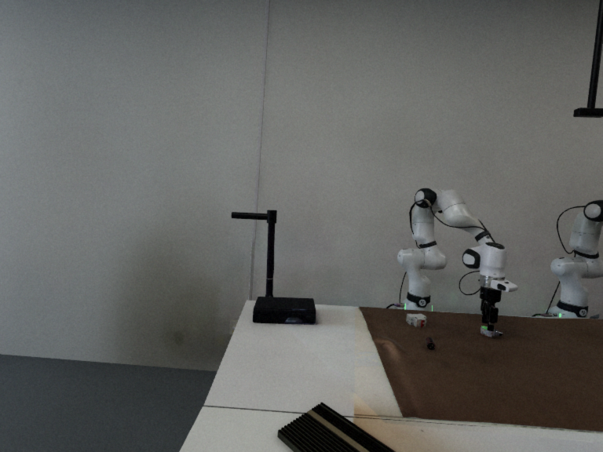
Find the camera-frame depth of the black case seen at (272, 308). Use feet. 4.3ft
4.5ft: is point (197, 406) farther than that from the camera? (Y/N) Y
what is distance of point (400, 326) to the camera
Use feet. 4.3ft
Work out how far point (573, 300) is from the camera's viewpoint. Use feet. 5.2ft
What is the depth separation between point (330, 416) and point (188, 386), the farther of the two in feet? 4.3ft
